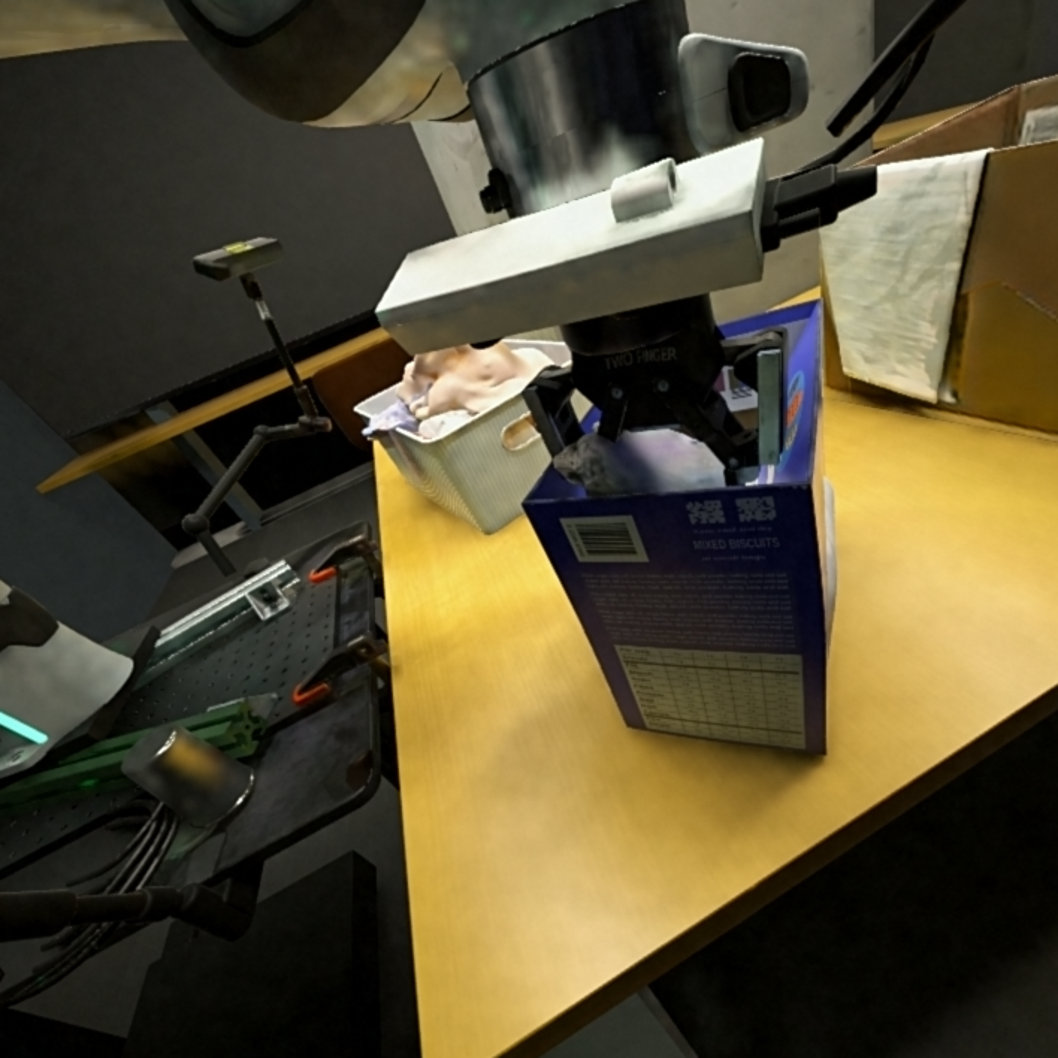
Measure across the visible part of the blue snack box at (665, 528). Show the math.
Real size ≈ 16.1 cm
Opposite edges: (533, 531), (826, 526)
Size in pixels = √((826 - 533)² + (531 - 526)²) = 293 px
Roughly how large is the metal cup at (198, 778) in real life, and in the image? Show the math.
Real size ≈ 10.5 cm
Opposite edges: (143, 736), (236, 808)
Size in pixels = √((236 - 143)² + (808 - 736)²) = 118 px
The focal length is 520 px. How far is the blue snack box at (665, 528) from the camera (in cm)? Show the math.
Distance from the camera = focal length × real size / size in pixels = 520 × 16.1 / 293 = 28.6 cm
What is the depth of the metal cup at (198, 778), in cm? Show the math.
Distance from the camera = focal length × real size / size in pixels = 520 × 10.5 / 118 = 46.3 cm
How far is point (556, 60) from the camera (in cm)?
17.1
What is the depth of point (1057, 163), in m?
0.429
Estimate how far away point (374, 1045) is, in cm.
90.7
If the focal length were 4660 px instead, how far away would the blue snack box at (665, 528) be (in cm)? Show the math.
Distance from the camera = focal length × real size / size in pixels = 4660 × 16.1 / 293 = 256.1 cm
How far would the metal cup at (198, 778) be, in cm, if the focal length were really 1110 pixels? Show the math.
Distance from the camera = focal length × real size / size in pixels = 1110 × 10.5 / 118 = 98.8 cm
